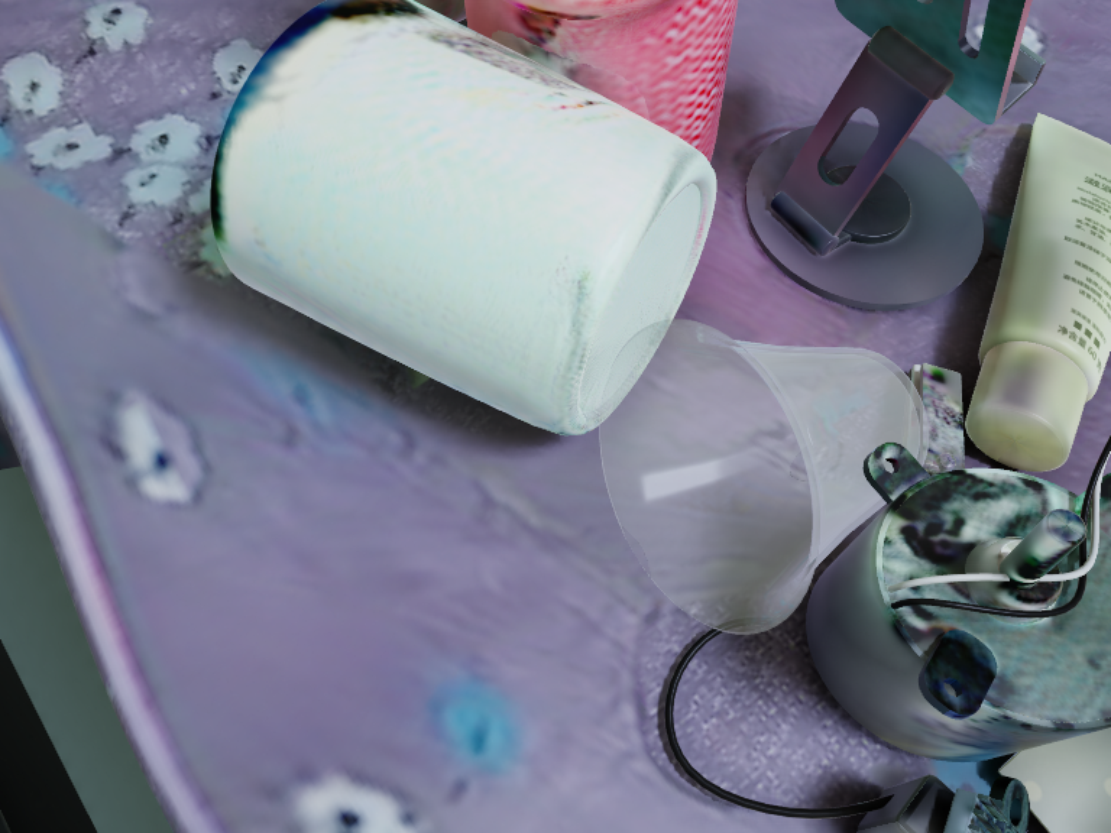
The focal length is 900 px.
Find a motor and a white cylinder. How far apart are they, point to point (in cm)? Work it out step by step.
Motor: pixel (974, 663), depth ≈ 18.2 cm
White cylinder: pixel (537, 207), depth ≈ 20.1 cm
Gap across the image ≈ 13.1 cm
Depth gap = 20.1 - 18.2 = 1.9 cm
Distance = √(gap across the image² + depth gap²) = √(13.1² + 1.9²) = 13.2 cm
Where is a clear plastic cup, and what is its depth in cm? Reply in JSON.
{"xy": [734, 517], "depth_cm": 25.0}
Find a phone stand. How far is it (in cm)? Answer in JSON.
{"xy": [893, 224], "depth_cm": 30.2}
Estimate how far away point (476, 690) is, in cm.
22.4
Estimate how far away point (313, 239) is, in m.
0.214
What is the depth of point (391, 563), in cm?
24.1
